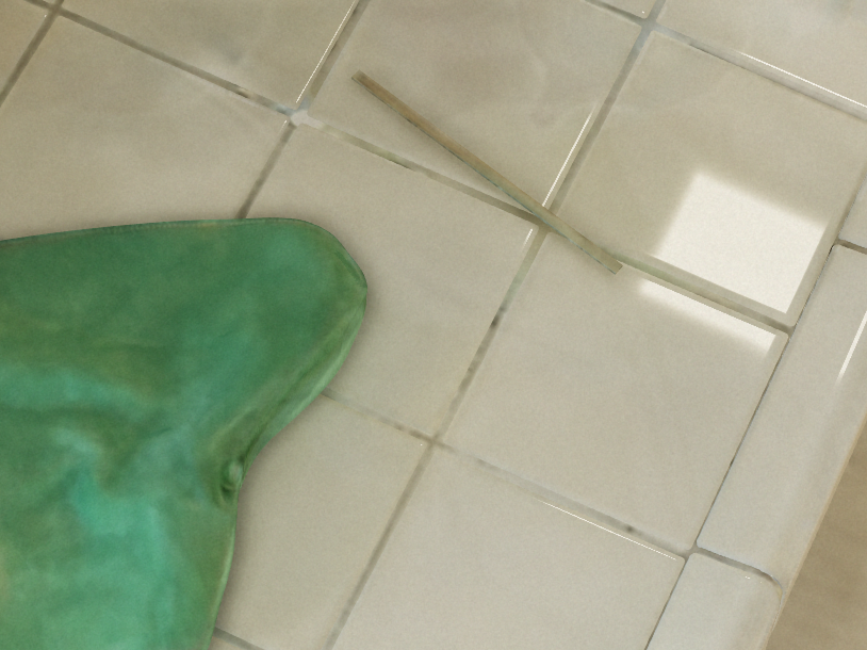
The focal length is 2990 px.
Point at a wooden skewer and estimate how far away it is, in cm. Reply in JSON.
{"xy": [583, 240], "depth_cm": 122.8}
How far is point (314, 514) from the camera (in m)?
1.164
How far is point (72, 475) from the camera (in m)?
1.149
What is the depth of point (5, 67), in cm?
123.1
